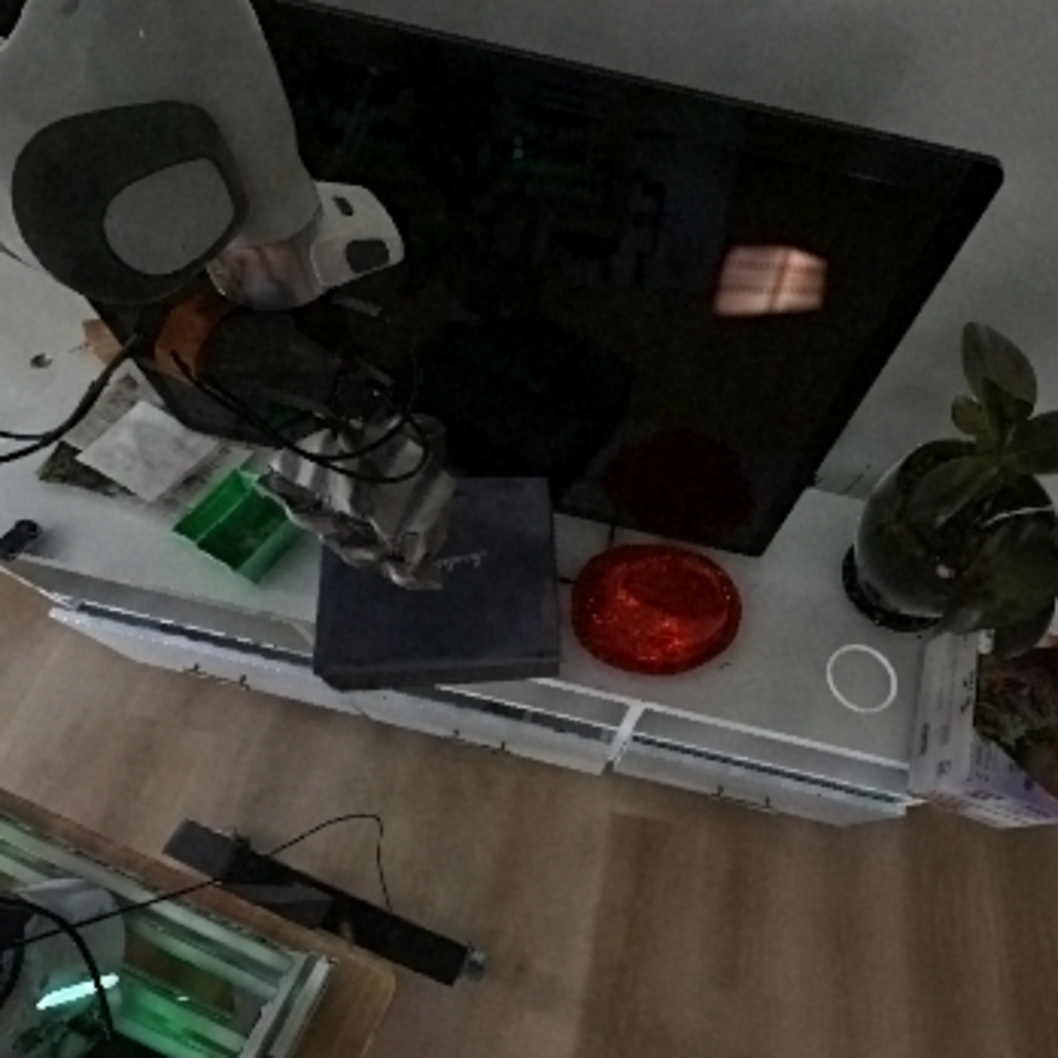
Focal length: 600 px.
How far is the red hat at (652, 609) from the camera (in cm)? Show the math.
Actual size ≈ 26.5 cm
Edge pixels: (571, 609), (741, 609)
Apparent size = 741 − 571 = 170 px
Distance = focal length × actual size / apparent size = 600 × 26.5 / 170 = 93.5 cm
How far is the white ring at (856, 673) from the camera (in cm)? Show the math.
Actual size ≈ 10.8 cm
Edge pixels: (836, 652), (888, 705)
Apparent size = √((888 − 836)² + (705 − 652)²) = 74 px
Distance = focal length × actual size / apparent size = 600 × 10.8 / 74 = 87.6 cm
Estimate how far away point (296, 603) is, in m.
0.898
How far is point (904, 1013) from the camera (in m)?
1.279
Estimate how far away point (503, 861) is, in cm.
132.9
